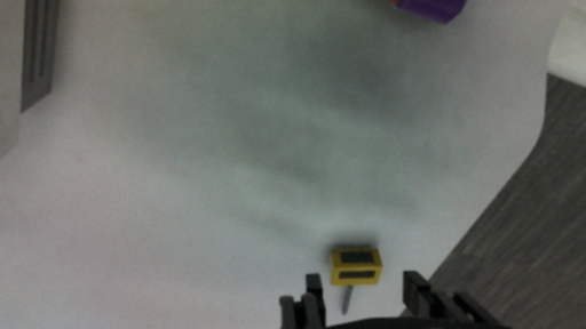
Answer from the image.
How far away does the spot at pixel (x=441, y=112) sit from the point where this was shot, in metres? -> 0.170 metres.
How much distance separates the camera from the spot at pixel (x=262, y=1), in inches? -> Its depth is about 5.5 inches.
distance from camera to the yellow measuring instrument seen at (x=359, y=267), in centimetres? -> It's about 20.9 centimetres away.
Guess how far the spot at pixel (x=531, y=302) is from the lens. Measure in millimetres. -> 1551 millimetres, roughly.
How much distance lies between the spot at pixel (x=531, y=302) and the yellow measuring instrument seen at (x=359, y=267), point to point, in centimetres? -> Best guess: 177.4 centimetres.
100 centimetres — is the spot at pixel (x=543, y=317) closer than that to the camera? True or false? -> false
